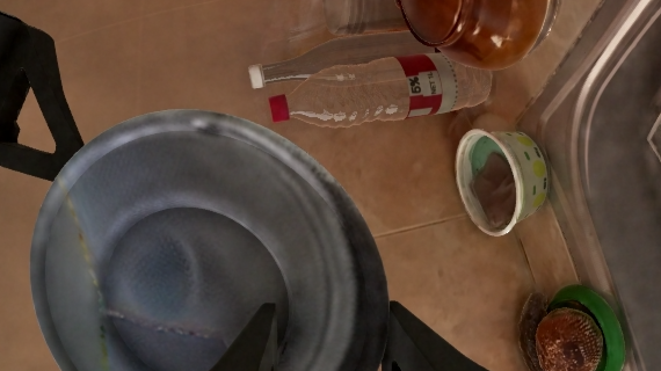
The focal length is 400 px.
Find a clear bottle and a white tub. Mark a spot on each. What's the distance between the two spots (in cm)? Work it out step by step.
Clear bottle: at (349, 106), depth ≈ 44.6 cm
White tub: at (532, 198), depth ≈ 39.5 cm
Offset across the image ≈ 23.0 cm
Depth offset = 44.6 - 39.5 = 5.1 cm
Straight-line distance = sqrt(offset across the image^2 + depth offset^2) = sqrt(23.0^2 + 5.1^2) = 23.6 cm
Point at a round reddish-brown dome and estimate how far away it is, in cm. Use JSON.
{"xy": [564, 327], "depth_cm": 34.1}
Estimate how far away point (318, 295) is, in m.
0.09
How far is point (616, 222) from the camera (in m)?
0.34
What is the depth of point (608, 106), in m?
0.32
